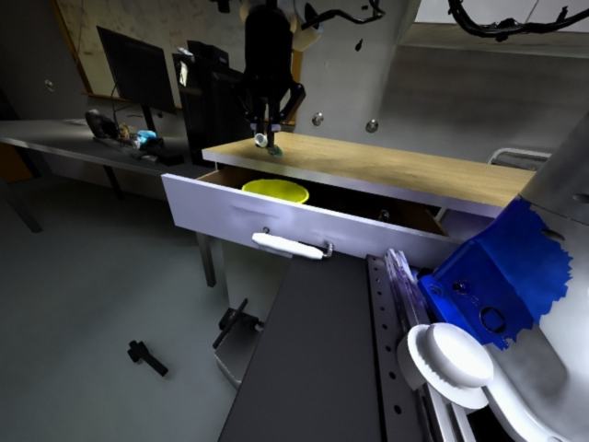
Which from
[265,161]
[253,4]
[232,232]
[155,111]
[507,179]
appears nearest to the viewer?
[253,4]

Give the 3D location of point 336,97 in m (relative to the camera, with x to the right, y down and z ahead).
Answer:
(0.269, -0.794, 1.158)

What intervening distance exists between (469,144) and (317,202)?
47.09 inches

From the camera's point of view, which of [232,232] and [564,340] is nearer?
[564,340]

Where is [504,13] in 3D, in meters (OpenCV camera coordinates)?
(0.771, -0.761, 0.662)

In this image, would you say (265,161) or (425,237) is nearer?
(425,237)

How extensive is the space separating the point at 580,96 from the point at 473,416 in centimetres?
169.8

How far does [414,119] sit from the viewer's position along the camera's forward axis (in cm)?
111.9

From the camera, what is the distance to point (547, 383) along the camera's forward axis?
0.448ft

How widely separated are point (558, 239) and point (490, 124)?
1.400 m

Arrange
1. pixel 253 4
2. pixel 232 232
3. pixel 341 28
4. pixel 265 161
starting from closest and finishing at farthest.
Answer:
pixel 253 4 → pixel 232 232 → pixel 265 161 → pixel 341 28

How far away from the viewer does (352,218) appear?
1.042 feet

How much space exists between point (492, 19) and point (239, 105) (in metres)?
1.068

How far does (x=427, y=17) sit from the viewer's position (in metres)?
0.710

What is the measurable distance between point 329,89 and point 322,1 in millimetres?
393

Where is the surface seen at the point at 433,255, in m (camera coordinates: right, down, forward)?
(0.237, 0.059, 0.307)

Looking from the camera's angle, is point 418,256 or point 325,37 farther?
point 325,37

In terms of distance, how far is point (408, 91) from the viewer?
1.063 meters

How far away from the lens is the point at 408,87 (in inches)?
41.45

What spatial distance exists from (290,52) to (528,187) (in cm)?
35.1

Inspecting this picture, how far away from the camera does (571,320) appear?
0.136 m

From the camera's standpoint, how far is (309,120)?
1.259 meters

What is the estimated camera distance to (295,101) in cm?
29.1
